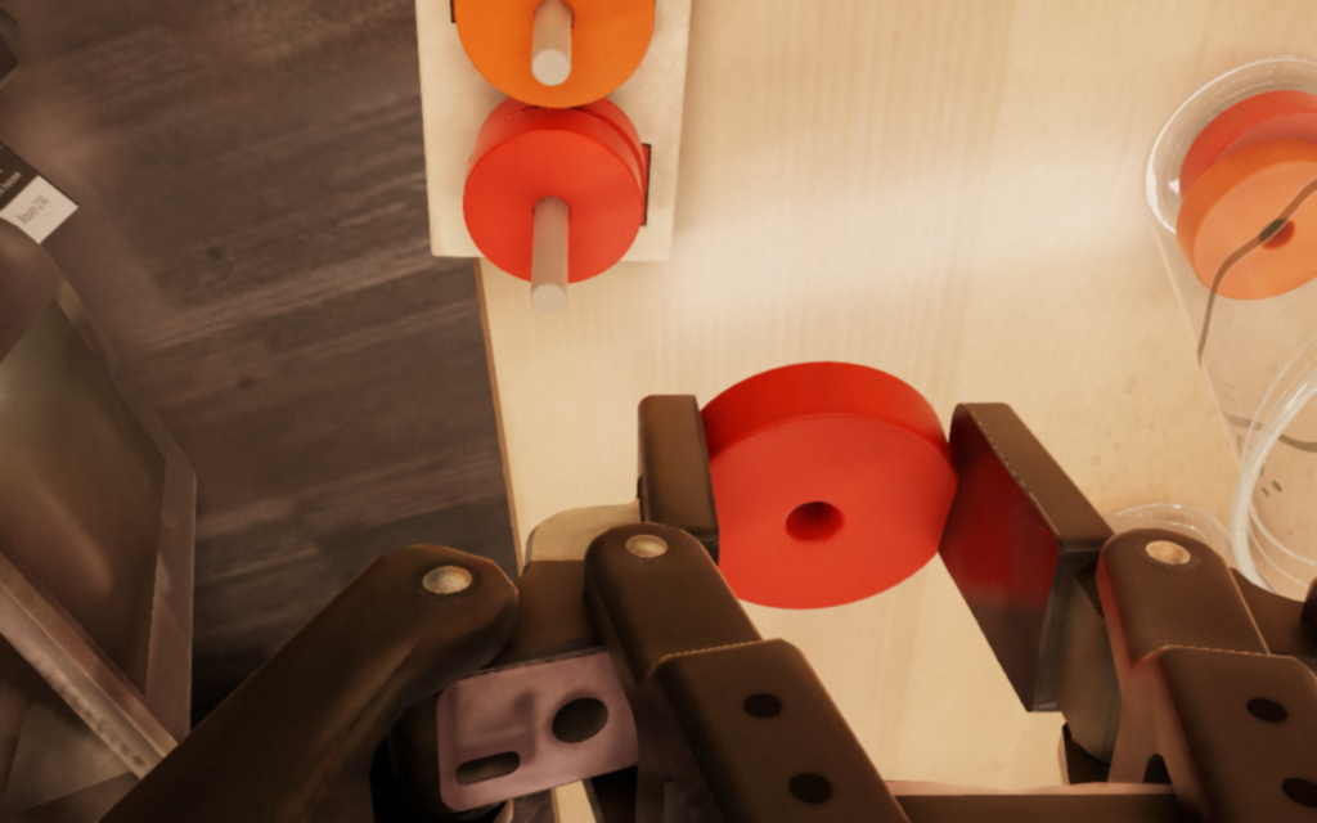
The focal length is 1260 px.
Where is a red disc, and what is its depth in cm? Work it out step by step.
Pixel: (608, 187)
Endpoints: (463, 196), (641, 196)
Apparent span = 641 - 463 = 178 px
Actual span ~ 3.6 cm
Distance = focal length * actual span / apparent span = 1260 * 3.6 / 178 = 25.5 cm
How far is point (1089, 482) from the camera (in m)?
0.36
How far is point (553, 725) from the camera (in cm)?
11.4
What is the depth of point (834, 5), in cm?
26.7
